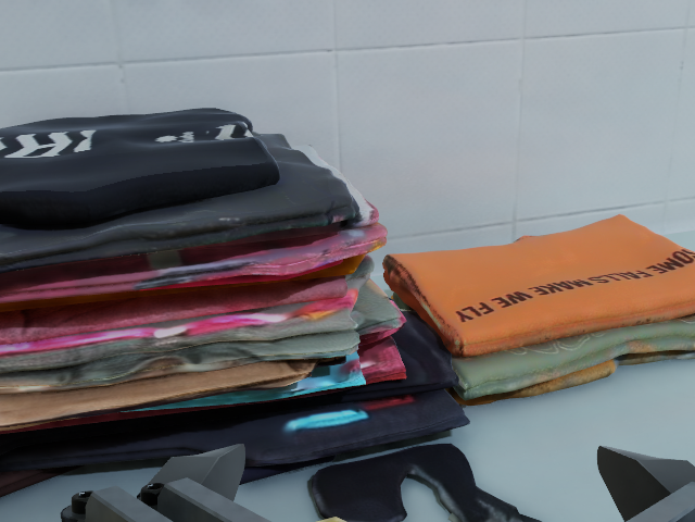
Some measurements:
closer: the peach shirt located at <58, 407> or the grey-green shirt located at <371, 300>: The peach shirt
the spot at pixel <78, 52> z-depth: 0.658 metres
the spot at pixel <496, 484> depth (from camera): 0.479 metres
